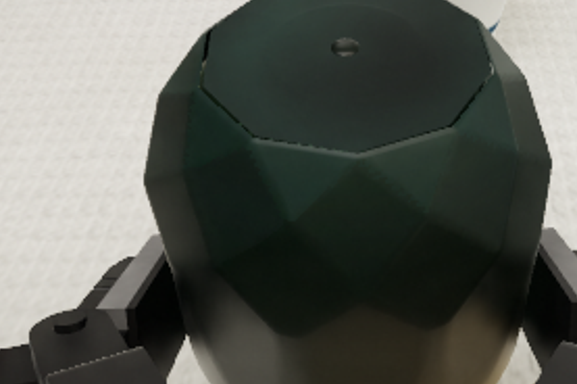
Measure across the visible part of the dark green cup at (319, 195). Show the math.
Actual size ≈ 6.4 cm
Edges: (143, 181), (545, 214)
Size in pixels = √((545 - 143)² + (214 - 181)²) = 403 px
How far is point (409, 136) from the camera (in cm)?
9.2
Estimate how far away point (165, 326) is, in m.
0.13
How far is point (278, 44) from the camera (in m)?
0.11
